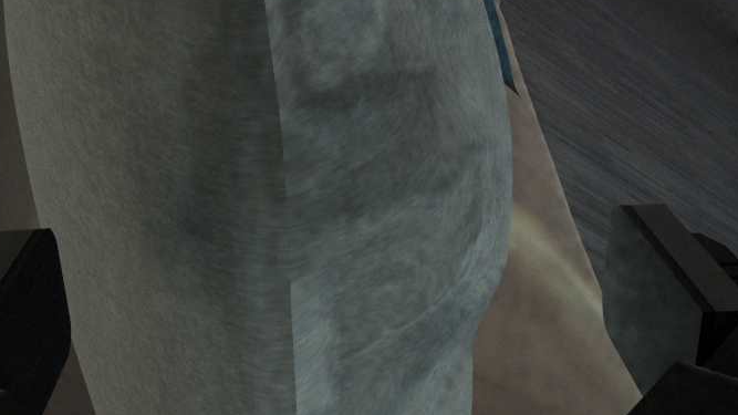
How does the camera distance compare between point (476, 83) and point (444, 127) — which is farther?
point (476, 83)

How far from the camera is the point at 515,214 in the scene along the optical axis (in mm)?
945

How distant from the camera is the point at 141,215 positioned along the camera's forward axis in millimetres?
153

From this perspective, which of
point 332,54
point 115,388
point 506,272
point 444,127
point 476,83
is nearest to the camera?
point 332,54

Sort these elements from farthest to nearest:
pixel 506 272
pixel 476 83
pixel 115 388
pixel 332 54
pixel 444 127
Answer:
pixel 506 272 → pixel 115 388 → pixel 476 83 → pixel 444 127 → pixel 332 54

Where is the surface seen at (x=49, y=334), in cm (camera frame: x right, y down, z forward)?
(-4.7, 1.9, 13.9)

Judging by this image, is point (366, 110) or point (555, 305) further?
point (555, 305)

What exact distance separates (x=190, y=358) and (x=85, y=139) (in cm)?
4.2

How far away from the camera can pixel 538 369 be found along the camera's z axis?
757mm

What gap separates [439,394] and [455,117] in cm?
7.9

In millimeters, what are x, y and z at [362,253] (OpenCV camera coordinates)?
(-1, 7, 145)

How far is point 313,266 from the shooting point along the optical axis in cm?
13.9

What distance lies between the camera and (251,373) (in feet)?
0.505

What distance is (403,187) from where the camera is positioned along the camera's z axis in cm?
13.9

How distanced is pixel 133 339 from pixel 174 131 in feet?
0.226

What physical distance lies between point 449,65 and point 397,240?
3.1cm

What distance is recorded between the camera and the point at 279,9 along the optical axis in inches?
4.48

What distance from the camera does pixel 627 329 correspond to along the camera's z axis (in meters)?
0.141

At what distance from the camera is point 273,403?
0.157 meters

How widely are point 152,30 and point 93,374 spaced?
13.3cm

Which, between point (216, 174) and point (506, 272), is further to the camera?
point (506, 272)

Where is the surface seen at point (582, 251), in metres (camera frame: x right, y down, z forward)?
(0.228, 0.047, 1.026)

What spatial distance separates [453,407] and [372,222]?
0.110m
